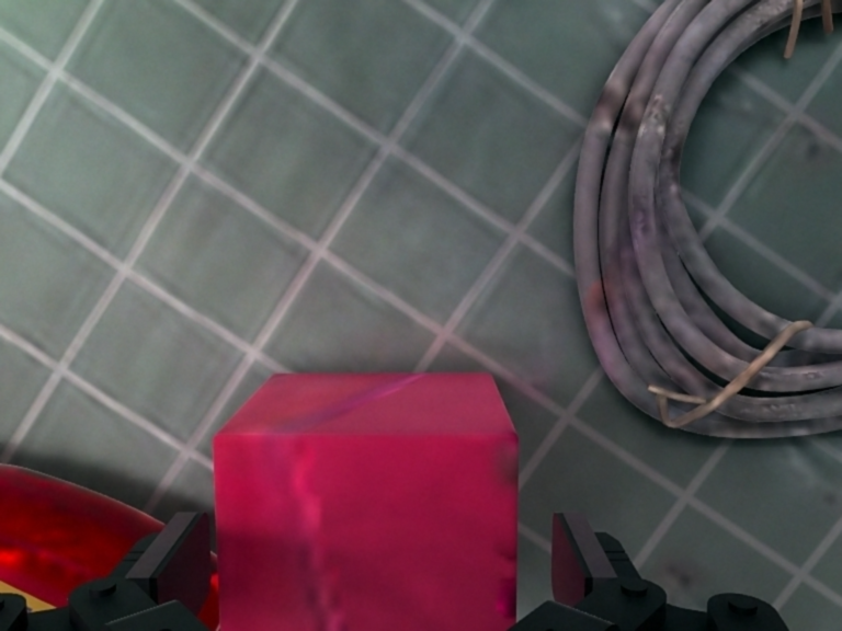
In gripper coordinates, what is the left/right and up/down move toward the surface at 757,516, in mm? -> 121 mm to the right and 17 mm down.
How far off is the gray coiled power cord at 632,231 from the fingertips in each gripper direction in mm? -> 73 mm to the right, 77 mm up and 43 mm forward.
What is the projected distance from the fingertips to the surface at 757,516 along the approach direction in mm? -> 54 mm.
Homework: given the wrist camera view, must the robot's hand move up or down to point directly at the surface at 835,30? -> Up.
